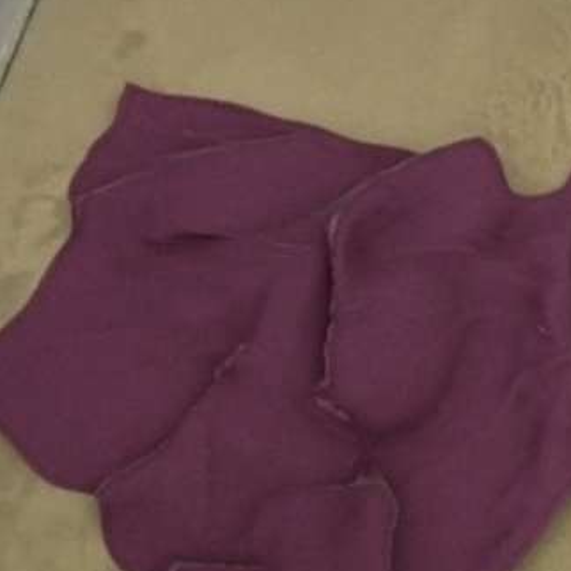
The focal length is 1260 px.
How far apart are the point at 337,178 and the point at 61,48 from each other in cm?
19.4

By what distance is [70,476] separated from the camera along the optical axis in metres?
0.607

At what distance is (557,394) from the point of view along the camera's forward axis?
0.602m

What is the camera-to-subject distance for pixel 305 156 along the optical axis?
69.0cm

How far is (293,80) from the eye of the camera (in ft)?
2.385

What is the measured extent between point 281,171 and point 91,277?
0.117 m

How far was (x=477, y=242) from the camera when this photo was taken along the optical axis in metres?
0.642

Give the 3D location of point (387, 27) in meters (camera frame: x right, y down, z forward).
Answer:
(0.060, -0.151, 0.743)

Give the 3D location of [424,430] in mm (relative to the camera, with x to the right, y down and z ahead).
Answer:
(67, 70, 608)

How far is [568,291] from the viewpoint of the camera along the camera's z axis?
0.628 meters

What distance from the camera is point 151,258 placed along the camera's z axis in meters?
0.664

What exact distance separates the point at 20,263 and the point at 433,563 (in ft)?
0.888

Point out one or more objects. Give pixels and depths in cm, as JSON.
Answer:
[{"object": "purple napkin", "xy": [302, 341], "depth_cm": 62.1}]

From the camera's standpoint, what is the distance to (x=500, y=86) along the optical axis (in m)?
0.715
